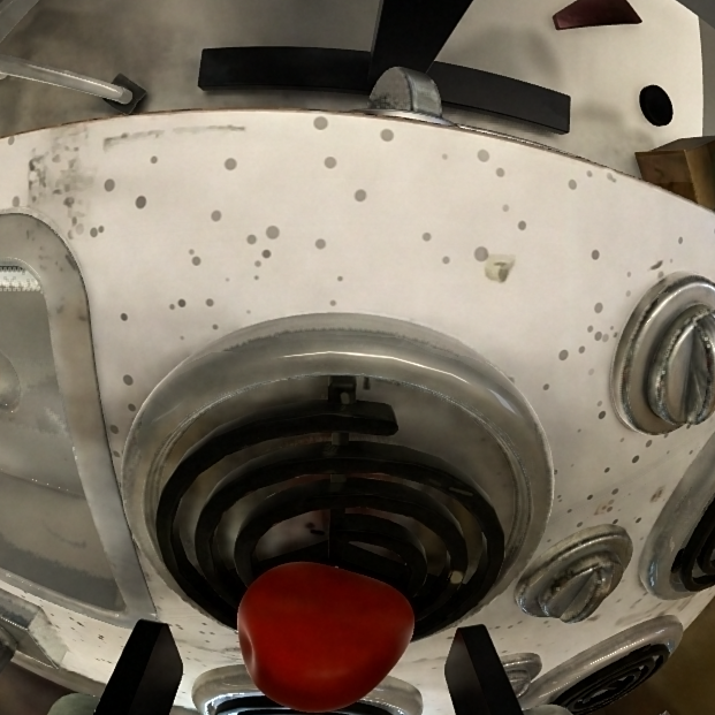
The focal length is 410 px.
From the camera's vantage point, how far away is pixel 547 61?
1.709 ft

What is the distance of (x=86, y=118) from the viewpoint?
514 mm

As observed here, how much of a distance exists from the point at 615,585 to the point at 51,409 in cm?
28.3

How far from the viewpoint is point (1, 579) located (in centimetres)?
13.7

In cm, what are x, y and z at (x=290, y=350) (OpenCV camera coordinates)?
(-1.4, -0.1, 8.5)

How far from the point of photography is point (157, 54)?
488mm

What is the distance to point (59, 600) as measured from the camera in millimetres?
137

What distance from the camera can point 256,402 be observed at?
0.095 metres

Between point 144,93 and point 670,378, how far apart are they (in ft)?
2.400

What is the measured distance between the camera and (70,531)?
0.171 m

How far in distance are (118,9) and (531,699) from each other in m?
1.027

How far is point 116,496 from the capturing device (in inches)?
4.42

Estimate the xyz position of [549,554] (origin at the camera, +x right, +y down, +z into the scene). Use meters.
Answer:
(0.072, 0.073, 0.127)

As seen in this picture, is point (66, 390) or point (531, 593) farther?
point (531, 593)

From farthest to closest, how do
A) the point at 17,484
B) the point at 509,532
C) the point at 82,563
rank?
1. the point at 17,484
2. the point at 82,563
3. the point at 509,532

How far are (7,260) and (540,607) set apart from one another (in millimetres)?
225

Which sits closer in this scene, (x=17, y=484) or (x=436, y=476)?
(x=436, y=476)
